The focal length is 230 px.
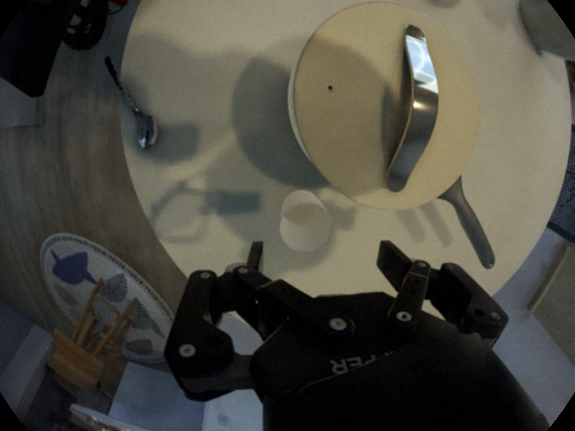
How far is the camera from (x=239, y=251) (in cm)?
36.8

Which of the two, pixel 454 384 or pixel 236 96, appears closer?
pixel 454 384

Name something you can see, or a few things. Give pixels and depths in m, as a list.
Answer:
- pot (460, 200): 0.223 m
- translucent cup (311, 230): 0.336 m
- cream round saucepan lid (379, 130): 0.177 m
- spoon (150, 131): 0.272 m

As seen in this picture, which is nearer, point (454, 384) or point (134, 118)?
point (454, 384)

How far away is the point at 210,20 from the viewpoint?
0.720ft

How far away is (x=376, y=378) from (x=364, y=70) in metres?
0.20

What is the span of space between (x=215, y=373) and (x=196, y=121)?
0.979ft

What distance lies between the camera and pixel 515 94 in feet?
0.85

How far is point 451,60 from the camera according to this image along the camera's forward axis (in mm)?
147

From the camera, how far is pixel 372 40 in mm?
143

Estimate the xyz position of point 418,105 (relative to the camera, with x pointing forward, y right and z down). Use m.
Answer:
(0.142, 0.098, -0.082)

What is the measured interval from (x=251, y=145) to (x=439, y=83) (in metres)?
0.24

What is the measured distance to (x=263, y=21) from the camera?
0.23 meters

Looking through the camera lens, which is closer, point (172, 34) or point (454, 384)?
point (454, 384)

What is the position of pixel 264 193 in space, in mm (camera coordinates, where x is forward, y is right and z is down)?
(330, -33, -31)

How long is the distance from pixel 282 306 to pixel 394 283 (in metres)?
0.09

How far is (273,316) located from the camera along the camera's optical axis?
94 mm

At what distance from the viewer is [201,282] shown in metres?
0.10
